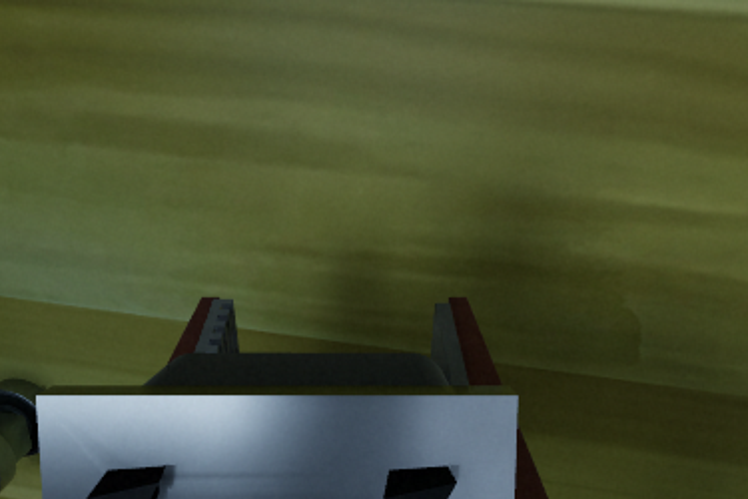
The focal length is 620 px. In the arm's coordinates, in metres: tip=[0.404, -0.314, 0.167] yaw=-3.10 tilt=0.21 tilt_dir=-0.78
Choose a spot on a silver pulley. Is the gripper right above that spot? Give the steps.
Silver pulley: at (2, 426)
Going straight down, the gripper lands at: (382, 215)
Error right in the picture ≈ -0.152 m
Error up in the picture ≈ -0.089 m
Picture right, in the arm's axes = (cos(yaw), sin(yaw)) = (cos(-3.10), sin(-3.10)) = (-0.999, -0.042)
Picture up, in the arm's axes = (-sin(yaw), cos(yaw)) = (0.042, -0.999)
Move = error right × picture right + error up × picture up = -0.152 × (-0.999, -0.042) + (-0.089) × (0.042, -0.999) = (0.148, 0.095) m
New position = tip + move = (0.404, -0.314) + (0.148, 0.095) = (0.552, -0.219) m
Length of the move = √(0.148² + 0.095²) = 0.176 m
Lined up (within 0.02 m)? 0.176 ≥ 0.02, so no
